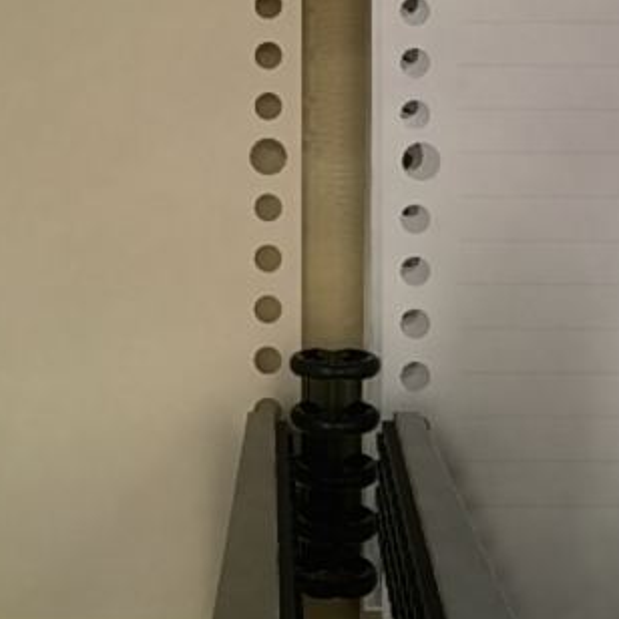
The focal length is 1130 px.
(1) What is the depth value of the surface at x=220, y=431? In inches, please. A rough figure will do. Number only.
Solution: 9
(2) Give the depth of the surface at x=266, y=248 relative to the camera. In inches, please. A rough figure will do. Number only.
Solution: 9
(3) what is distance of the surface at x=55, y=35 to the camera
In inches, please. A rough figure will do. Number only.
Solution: 8
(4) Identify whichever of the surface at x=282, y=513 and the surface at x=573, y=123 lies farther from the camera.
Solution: surface at x=573, y=123
